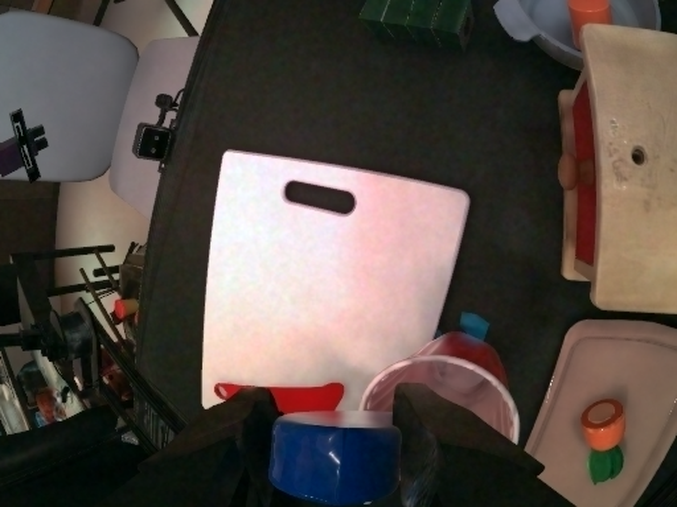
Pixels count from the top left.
Next: the dark green block at (x=368, y=16) or the toy carrot at (x=602, y=427), which is closer to the camera?
The toy carrot
Next: the blue handled utensil at (x=339, y=441) or the white cutting board at (x=349, y=283), which is closer to the camera?
The blue handled utensil
Next: pixel (x=599, y=190) or pixel (x=454, y=254), which is closer to the camera?
Pixel (x=599, y=190)
Next: pixel (x=492, y=103) or pixel (x=49, y=353), which is closer to the camera?
Pixel (x=492, y=103)
